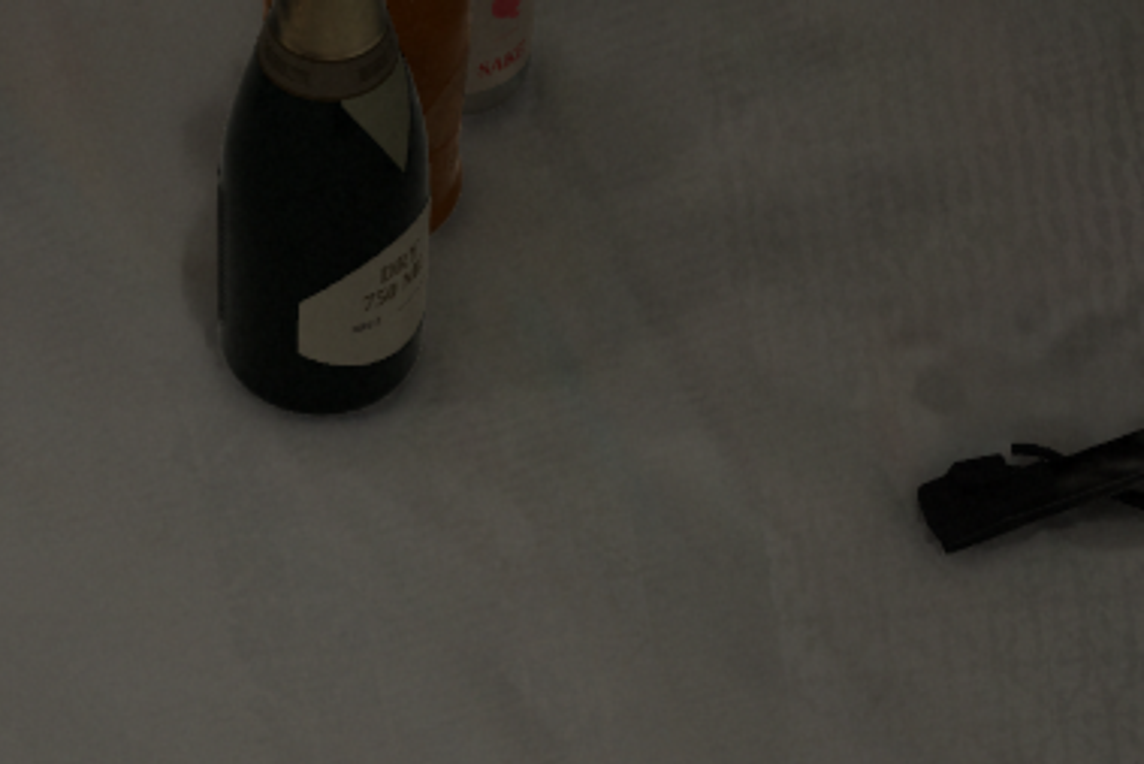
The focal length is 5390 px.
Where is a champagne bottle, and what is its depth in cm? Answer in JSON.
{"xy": [339, 321], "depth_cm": 224.5}
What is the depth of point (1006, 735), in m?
2.20
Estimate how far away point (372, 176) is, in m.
2.19
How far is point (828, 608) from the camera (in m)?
2.24
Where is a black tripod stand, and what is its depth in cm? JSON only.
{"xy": [982, 499], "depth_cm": 225.0}
